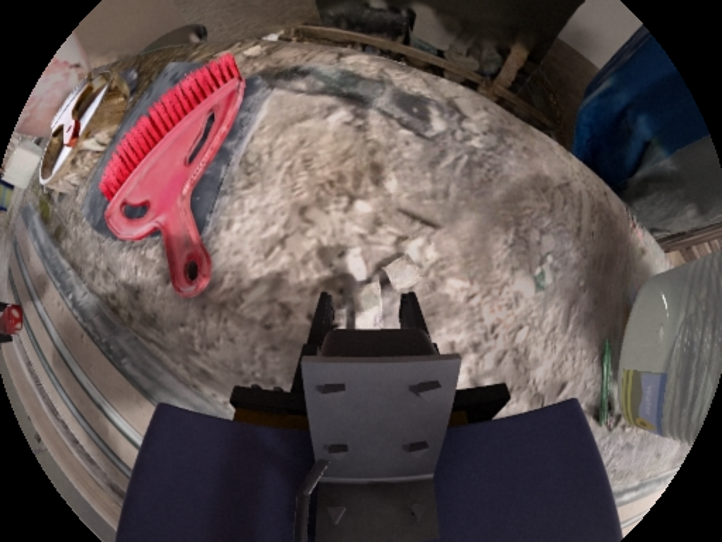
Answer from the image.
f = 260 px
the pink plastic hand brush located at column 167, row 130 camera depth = 16.2 centimetres
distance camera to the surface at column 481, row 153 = 16.6 centimetres
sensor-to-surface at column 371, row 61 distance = 17.5 centimetres
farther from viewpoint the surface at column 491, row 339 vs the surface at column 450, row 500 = The surface at column 491, row 339
